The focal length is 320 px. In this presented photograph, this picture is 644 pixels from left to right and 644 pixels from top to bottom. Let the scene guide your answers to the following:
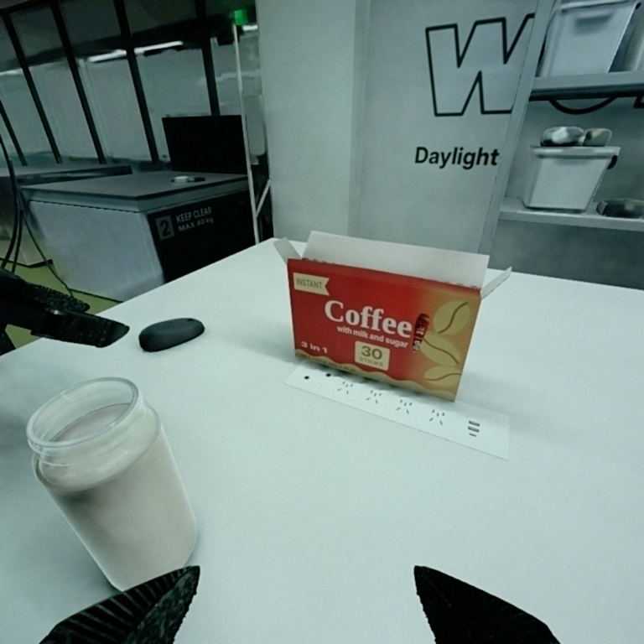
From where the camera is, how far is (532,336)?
22.47 inches

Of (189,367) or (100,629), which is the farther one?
(189,367)

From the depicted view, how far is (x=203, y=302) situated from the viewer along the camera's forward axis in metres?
0.697

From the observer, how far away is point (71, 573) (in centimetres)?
26.5

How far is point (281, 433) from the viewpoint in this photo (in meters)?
0.389

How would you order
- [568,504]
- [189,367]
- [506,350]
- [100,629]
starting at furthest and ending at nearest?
[506,350] > [189,367] > [568,504] > [100,629]

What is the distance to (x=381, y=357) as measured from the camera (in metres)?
0.445

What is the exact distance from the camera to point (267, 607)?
245 millimetres

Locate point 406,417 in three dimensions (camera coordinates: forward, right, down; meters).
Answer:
(0.409, 0.106, 0.120)

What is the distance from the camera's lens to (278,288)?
756 millimetres

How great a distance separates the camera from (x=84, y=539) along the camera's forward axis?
212mm

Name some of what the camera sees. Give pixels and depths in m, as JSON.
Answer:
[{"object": "whitish cylindrical container", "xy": [108, 442], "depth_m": 0.187}, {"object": "red coffee carton", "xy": [375, 308], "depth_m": 0.412}, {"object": "black computer mouse", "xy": [149, 340], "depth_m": 0.526}]

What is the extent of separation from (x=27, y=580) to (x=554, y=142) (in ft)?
6.872

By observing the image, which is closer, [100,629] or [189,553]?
[100,629]

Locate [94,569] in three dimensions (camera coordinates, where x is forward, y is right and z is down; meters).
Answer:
(0.268, -0.188, 0.204)

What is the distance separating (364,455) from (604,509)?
22.9 centimetres

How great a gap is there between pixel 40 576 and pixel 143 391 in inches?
8.72

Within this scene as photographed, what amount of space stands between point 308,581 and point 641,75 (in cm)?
196.5
